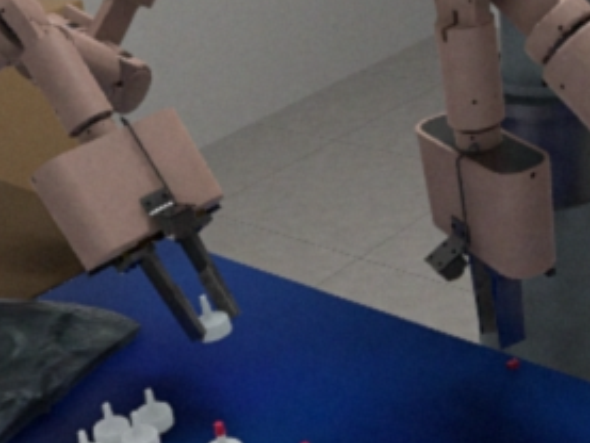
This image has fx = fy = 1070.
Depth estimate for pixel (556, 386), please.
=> Approx. 957 mm.
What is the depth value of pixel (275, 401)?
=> Approx. 991 mm.
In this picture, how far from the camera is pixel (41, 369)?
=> Approx. 1053 mm.
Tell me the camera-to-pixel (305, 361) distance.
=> Approx. 1047 mm.
